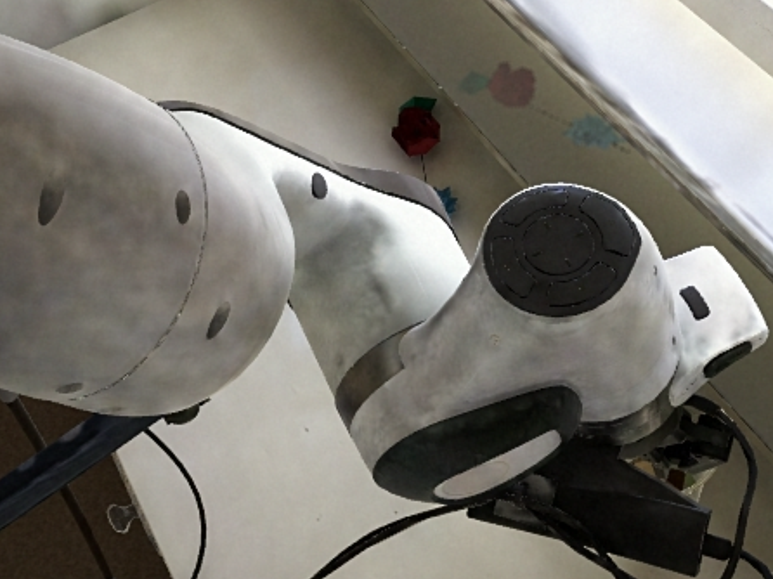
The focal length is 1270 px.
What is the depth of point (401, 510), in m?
1.022
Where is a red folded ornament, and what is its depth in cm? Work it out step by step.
Location: (413, 129)
Endpoints: (400, 148), (431, 114)
Size in pixels = √((431 − 400)² + (148 − 114)²) = 46 px
Real size ≈ 4.6 cm
Distance from the camera = focal length × real size / size in pixels = 1270 × 4.6 / 46 = 127.0 cm
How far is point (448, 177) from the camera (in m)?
1.247
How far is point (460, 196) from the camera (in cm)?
122.7
